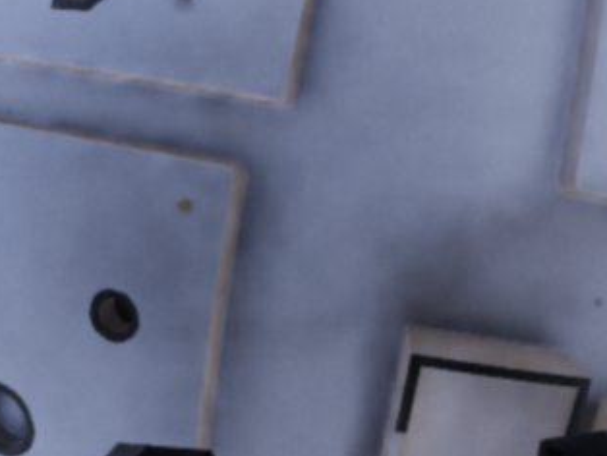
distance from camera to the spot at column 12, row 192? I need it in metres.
0.140

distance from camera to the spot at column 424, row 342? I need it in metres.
0.130

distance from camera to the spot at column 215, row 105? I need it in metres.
0.140

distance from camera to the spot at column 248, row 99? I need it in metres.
0.139

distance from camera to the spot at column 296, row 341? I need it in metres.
0.144

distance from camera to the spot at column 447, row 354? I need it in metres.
0.123

